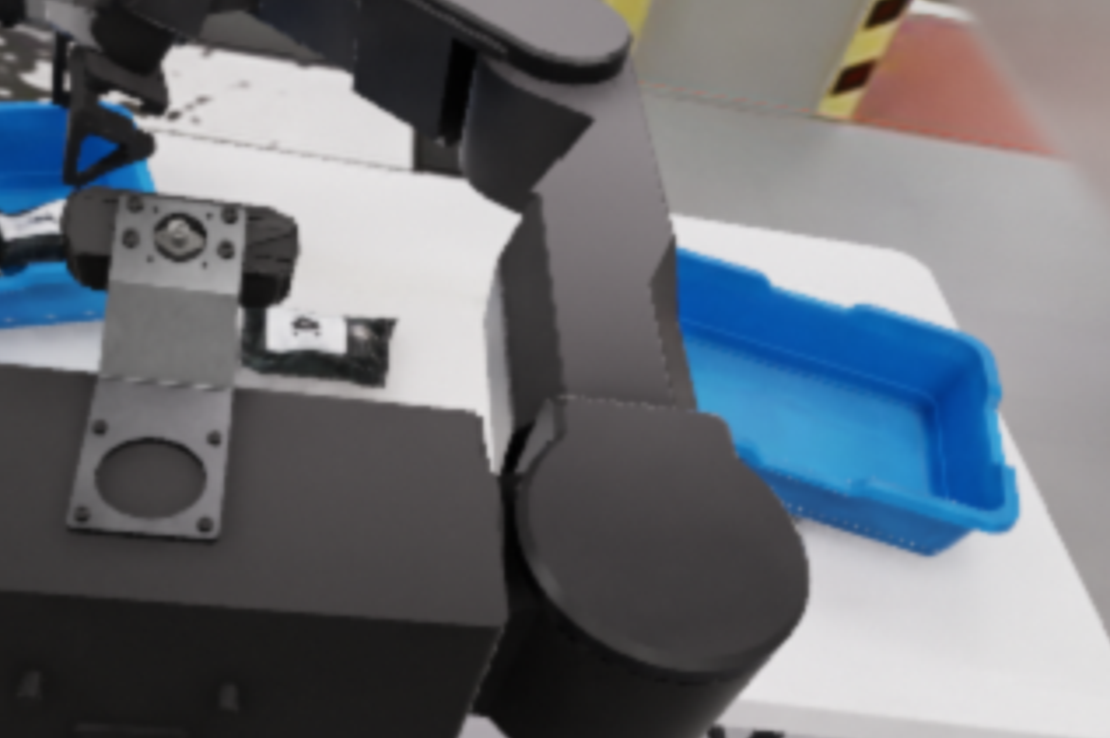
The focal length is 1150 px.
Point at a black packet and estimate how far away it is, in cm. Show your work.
Location: (365, 341)
Endpoints: (242, 337), (388, 353)
Apparent size = √((388 - 242)² + (353 - 337)²) = 147 px
True size ≈ 12.0 cm
Distance = focal length × true size / apparent size = 1150 × 12.0 / 147 = 93.9 cm
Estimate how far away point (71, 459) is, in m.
0.420
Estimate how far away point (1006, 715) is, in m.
0.812
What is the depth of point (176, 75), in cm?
264.6
